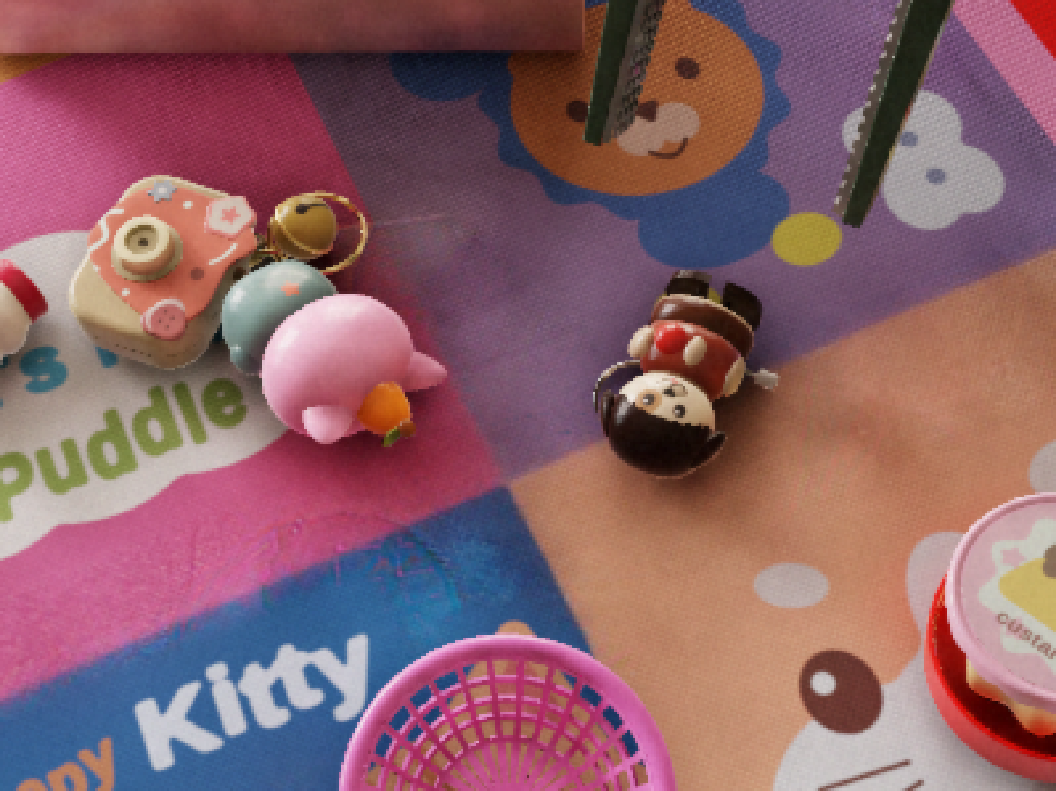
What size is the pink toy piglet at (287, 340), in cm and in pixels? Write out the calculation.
Physical size ≈ 6.2 cm
Edge pixels: (222, 306), (407, 402)
Size in the image = √((407 - 222)² + (402 - 306)²) = 208 px
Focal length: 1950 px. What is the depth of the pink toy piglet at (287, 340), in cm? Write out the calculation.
Depth = focal length · physical size / size in the image = 1950 · 6.2 / 208 = 58.1 cm
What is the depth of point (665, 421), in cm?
52.8
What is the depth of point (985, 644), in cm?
46.7
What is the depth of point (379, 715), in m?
0.479
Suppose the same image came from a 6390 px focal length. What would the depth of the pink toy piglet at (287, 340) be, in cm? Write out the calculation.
Depth = focal length · physical size / size in the image = 6390 · 6.2 / 208 = 190.5 cm
